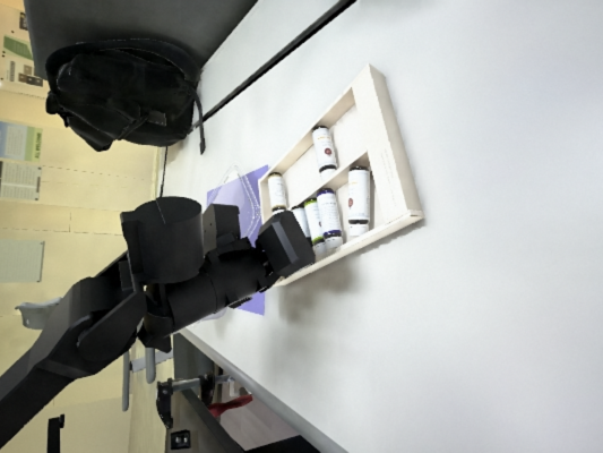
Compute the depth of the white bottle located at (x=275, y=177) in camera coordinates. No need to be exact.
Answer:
About 57 cm.
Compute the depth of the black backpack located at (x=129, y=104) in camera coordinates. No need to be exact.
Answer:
About 96 cm.
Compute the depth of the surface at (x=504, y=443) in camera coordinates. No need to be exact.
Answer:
About 28 cm.
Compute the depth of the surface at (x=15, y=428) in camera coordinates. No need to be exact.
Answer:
About 33 cm.
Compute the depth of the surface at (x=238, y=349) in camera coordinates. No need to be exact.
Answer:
About 70 cm.
